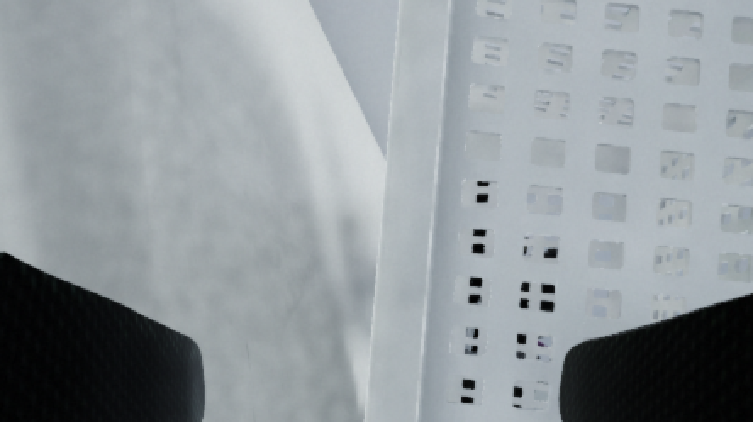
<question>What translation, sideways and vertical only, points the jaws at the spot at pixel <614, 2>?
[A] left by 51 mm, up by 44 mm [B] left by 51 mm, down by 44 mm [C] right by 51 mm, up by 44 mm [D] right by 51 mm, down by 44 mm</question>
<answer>C</answer>
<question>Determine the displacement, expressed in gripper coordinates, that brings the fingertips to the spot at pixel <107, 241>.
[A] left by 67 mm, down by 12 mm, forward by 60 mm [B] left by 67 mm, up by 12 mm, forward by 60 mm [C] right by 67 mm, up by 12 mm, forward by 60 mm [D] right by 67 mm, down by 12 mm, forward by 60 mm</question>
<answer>A</answer>
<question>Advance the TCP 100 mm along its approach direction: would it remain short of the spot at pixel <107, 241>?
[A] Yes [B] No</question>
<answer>B</answer>
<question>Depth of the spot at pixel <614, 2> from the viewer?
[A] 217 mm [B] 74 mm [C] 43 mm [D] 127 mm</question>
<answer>D</answer>
